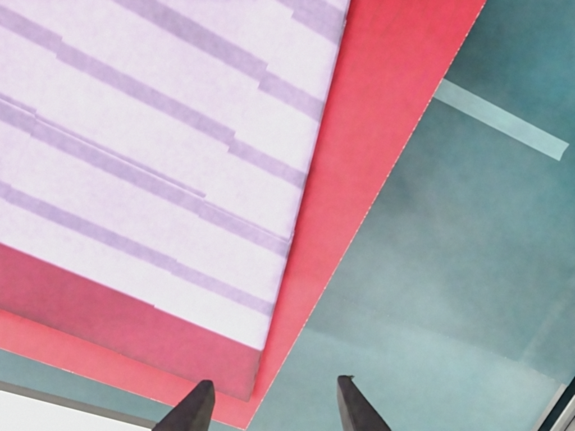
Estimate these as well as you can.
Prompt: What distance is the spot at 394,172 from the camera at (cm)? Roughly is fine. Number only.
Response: 23

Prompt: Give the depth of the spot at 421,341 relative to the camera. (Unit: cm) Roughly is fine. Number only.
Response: 26

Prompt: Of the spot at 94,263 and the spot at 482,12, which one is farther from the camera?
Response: spot at 482,12

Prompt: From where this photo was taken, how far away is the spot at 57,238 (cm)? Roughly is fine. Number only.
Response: 13

